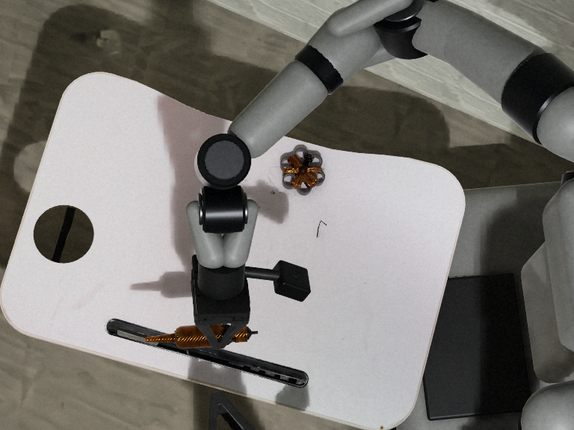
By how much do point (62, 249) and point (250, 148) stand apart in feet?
2.24

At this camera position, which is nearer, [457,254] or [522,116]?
[522,116]

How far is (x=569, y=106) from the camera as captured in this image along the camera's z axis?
77.05 inches

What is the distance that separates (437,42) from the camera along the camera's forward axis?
6.842 ft

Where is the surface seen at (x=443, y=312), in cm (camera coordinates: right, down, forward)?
(22.1, 13.8, 253.2)

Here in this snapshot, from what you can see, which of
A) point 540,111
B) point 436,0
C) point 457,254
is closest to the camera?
point 540,111

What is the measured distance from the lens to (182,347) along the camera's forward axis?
2253mm

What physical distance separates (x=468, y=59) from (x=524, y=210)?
1.883 ft

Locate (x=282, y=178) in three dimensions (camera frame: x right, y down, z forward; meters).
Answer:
(-0.006, -0.051, 2.485)

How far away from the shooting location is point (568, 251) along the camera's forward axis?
2.02m

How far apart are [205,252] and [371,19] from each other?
0.34m

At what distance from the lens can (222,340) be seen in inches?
88.29

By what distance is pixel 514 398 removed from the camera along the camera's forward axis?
2.51 m

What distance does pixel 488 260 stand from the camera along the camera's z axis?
100.86 inches

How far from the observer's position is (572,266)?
79.27 inches

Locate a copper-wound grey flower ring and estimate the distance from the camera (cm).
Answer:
[302,168], 248.6 cm

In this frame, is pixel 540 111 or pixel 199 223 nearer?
pixel 540 111

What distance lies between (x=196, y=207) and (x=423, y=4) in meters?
0.36
